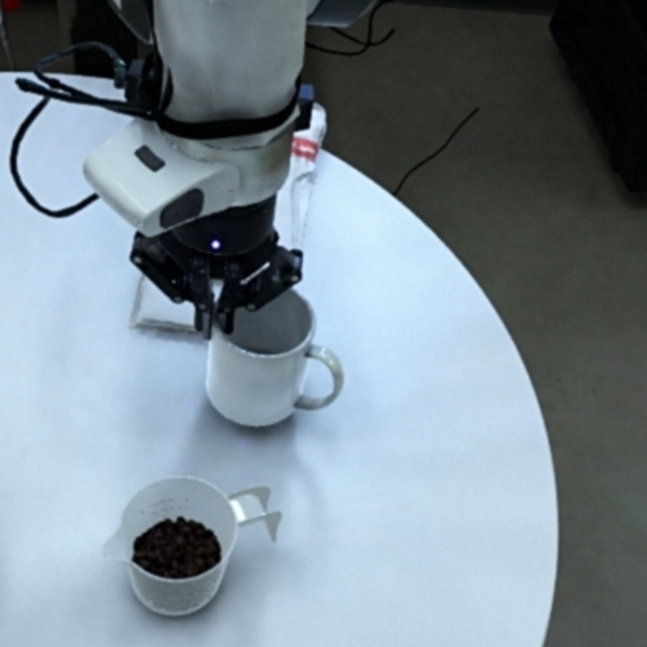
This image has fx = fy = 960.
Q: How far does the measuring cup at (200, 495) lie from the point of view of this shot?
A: It's about 2.4 feet away.
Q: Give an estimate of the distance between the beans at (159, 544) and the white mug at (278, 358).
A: ~0.5 feet
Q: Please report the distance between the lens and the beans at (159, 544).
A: It's about 2.4 feet away.
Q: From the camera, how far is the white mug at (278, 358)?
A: The depth is 2.4 feet.
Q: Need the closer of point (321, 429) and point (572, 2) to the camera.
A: Point (321, 429) is closer.
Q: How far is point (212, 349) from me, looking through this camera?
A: Roughly 2.5 feet.
